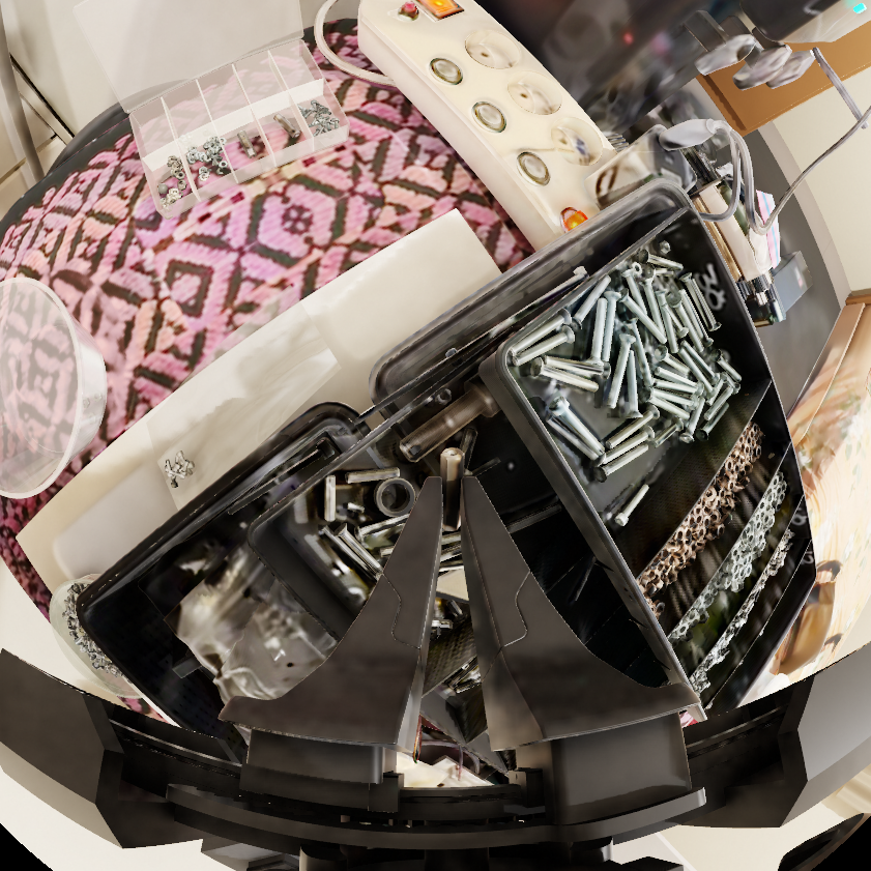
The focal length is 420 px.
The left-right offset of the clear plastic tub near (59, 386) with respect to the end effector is ten inches left.
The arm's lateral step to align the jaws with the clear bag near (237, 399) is four inches left.
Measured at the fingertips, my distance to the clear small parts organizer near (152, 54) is twelve inches.
